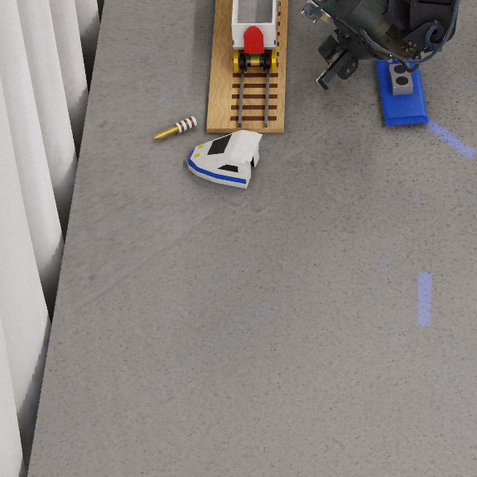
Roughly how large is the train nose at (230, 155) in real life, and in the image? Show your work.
Physical size ≈ 8.9 cm
Edges: (193, 148), (257, 161)
Apparent size = √((257 - 193)² + (161 - 148)²) = 65 px
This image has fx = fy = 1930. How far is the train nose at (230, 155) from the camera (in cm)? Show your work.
Depth = focal length · physical size / apparent size = 1930 · 8.9 / 65 = 264.3 cm
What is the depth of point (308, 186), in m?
2.594
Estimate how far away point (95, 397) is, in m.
2.351
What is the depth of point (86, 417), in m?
2.331
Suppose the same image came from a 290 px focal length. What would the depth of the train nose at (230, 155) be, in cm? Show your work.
Depth = focal length · physical size / apparent size = 290 · 8.9 / 65 = 39.7 cm
